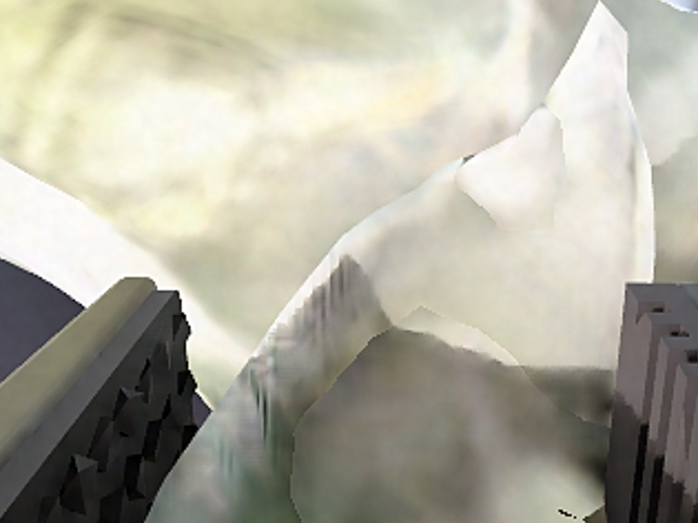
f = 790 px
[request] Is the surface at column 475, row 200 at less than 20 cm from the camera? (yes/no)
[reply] yes
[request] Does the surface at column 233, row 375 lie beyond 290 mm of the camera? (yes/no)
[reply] no
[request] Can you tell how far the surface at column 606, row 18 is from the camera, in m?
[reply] 0.080 m
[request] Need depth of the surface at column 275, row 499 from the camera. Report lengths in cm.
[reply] 6.3 cm
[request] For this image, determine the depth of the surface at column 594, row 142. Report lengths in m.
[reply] 0.081 m
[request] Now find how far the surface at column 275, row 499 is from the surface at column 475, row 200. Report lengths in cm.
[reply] 3.5 cm
